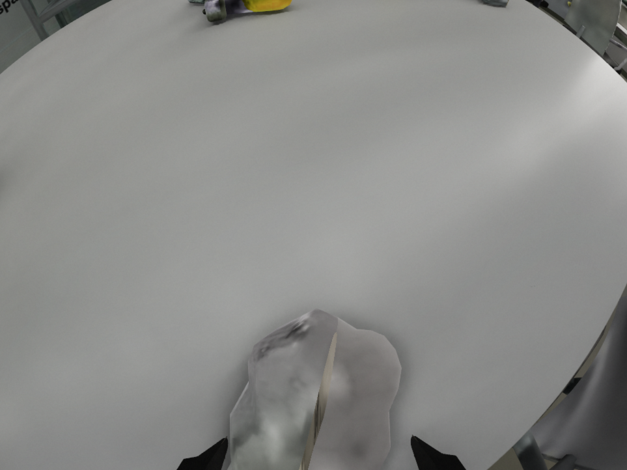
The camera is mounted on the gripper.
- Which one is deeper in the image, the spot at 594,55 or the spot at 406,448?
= spot at 594,55
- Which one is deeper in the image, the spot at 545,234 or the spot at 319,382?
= spot at 545,234
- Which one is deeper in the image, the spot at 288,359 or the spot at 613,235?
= spot at 613,235
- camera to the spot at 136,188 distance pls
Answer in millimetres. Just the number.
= 235
